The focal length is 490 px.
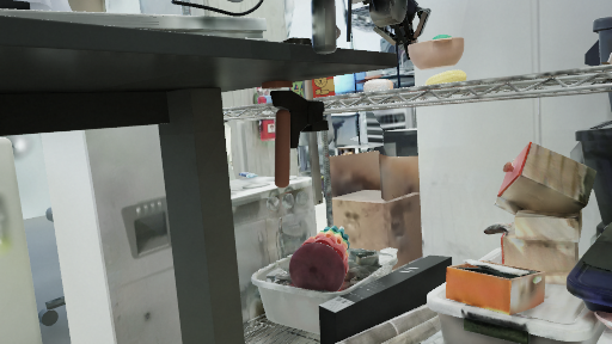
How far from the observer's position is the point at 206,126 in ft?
2.208

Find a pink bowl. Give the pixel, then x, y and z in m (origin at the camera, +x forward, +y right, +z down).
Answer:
(427, 50), at (1.016, 0.254, -0.254)

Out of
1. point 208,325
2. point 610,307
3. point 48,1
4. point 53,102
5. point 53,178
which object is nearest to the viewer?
point 48,1

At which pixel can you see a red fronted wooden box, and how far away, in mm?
(534,171), 1000 mm

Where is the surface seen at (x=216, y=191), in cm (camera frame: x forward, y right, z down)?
(69.0, -12.7, 2.8)

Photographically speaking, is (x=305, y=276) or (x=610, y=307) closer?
(x=610, y=307)

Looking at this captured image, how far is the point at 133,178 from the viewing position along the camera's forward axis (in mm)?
1129

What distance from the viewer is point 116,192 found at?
109.9 cm

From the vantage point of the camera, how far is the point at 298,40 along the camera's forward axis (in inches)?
27.28

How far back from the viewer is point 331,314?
109.2 centimetres

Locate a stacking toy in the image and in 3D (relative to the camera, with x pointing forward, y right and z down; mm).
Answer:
[319, 271], at (1191, 34, 245)

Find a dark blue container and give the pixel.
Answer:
(580,282)

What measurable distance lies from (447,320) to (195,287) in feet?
1.679

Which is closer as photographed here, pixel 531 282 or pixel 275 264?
pixel 531 282

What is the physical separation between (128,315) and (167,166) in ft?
1.900

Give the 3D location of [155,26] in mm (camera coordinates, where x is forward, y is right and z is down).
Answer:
(508, -157, -152)

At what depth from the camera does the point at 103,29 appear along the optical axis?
30.6cm

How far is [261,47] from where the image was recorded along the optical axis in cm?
41.4

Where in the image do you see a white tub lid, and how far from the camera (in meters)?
[575, 326], 0.798 meters

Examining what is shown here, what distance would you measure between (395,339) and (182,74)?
83.7 centimetres

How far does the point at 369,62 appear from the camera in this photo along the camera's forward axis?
21.50 inches

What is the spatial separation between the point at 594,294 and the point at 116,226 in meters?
0.951

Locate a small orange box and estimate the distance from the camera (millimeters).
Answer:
[458,288], 931 millimeters
